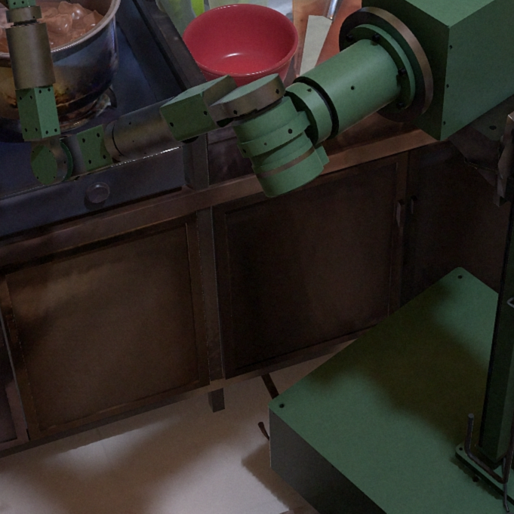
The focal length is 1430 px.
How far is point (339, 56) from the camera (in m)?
1.895
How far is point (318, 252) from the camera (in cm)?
267.5
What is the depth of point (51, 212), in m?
2.374
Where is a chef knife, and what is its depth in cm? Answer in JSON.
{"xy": [315, 39], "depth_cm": 244.7}
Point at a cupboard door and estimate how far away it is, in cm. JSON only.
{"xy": [64, 343], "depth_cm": 259.4}
